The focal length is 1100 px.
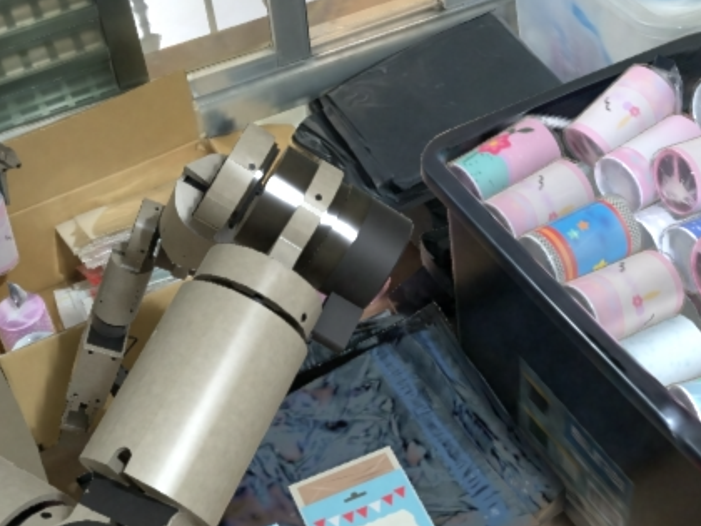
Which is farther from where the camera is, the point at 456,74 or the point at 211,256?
the point at 456,74

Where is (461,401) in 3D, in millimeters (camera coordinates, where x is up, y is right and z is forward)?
(-163, 129, 1299)

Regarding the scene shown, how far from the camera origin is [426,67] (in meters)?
1.633

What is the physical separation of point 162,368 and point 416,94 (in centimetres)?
99.4

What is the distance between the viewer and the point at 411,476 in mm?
1252

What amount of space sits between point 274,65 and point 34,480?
0.953 m

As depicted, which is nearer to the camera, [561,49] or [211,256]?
[211,256]

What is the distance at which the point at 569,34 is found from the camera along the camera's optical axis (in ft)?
5.079

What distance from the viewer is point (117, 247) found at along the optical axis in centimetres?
101.9

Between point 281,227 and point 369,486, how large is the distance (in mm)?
567

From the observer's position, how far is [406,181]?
4.907ft

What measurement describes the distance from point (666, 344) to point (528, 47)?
0.703 m

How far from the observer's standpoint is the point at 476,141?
4.005 ft

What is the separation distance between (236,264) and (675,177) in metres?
0.576

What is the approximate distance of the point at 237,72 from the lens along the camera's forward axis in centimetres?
158.7

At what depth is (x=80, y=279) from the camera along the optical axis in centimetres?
162.1

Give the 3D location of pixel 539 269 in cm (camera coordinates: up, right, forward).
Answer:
(-0.6, 17.7, 104.8)

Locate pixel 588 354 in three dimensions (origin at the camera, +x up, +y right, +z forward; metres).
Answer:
(-0.081, 0.209, 0.984)

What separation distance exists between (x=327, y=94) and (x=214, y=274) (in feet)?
3.119

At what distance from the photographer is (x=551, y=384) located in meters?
1.144
